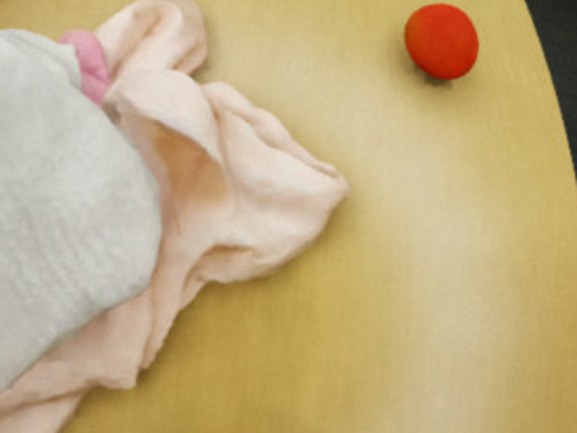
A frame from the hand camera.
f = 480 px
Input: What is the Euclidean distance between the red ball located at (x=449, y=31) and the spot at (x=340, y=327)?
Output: approx 16.9 cm
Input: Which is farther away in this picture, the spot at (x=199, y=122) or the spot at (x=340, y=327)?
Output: The farther one is the spot at (x=340, y=327).
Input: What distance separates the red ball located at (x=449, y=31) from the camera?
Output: 24.4 cm or so.
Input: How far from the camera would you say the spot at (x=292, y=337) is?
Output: Maybe 20.8 cm.
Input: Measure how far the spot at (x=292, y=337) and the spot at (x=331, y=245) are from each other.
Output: It's about 4.8 cm.
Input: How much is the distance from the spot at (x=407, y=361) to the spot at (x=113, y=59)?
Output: Best guess: 20.5 cm.
